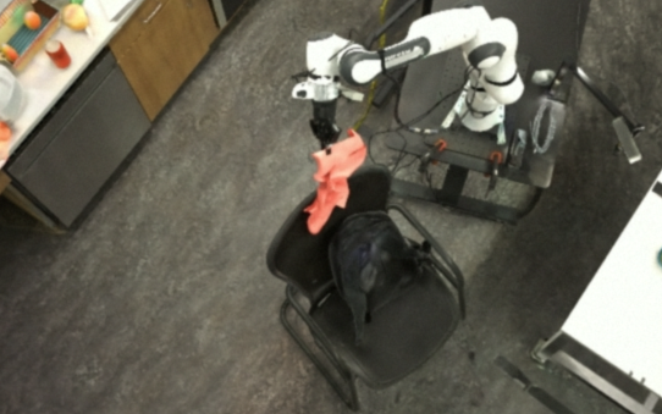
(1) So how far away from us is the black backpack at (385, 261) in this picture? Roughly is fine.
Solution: 3.1 m.
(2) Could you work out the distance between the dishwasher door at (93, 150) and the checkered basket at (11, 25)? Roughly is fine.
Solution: 0.6 m.
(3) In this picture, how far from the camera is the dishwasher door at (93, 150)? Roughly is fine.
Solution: 3.6 m.
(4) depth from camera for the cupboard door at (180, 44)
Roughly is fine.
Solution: 3.7 m.
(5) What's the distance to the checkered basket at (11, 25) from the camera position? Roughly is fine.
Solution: 3.2 m.
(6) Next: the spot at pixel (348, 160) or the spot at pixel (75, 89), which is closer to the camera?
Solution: The spot at pixel (348, 160).
